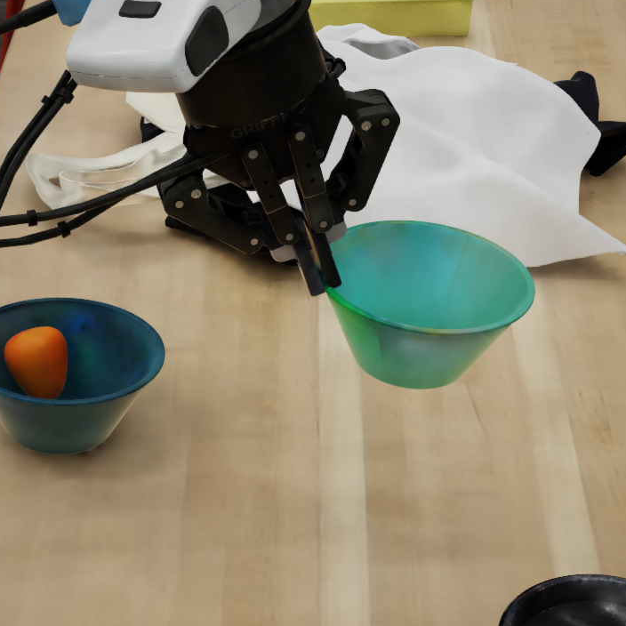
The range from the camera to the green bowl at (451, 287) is 3.8 feet.
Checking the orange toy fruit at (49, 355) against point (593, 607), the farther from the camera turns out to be the orange toy fruit at (49, 355).
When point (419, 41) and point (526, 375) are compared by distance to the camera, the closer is point (526, 375).
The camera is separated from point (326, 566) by 3.7 feet.
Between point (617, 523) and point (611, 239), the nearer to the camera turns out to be point (617, 523).
